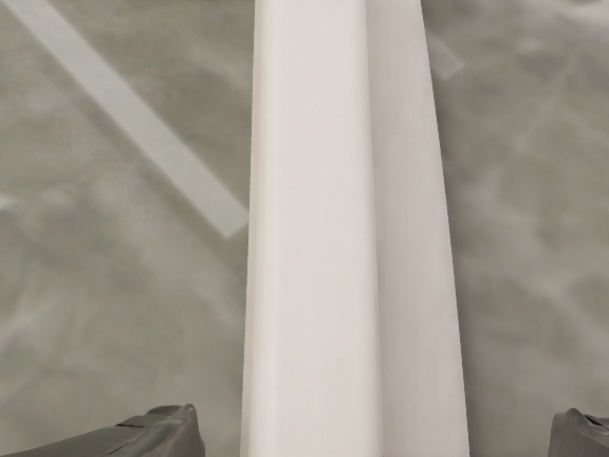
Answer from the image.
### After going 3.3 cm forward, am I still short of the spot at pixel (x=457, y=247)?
Yep

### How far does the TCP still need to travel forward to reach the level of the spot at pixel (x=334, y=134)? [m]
Approximately 0.013 m.

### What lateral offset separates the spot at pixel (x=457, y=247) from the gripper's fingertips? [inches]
Roughly 0.8 in right.

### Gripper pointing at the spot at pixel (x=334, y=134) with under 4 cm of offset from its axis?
Yep

